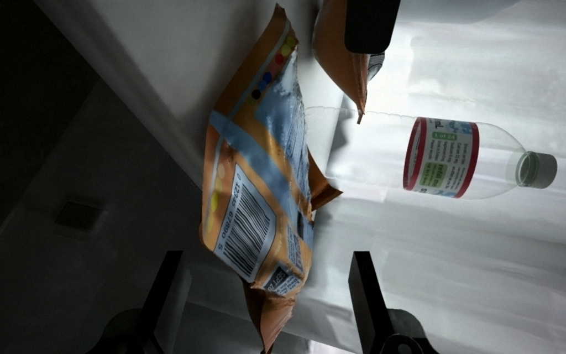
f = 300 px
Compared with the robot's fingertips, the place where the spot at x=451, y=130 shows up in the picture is higher.
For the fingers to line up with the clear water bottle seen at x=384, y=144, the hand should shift 8 cm right.
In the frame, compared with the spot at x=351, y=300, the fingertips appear higher.
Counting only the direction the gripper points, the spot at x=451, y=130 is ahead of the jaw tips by 10 cm.
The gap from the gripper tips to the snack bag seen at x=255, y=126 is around 6 cm.
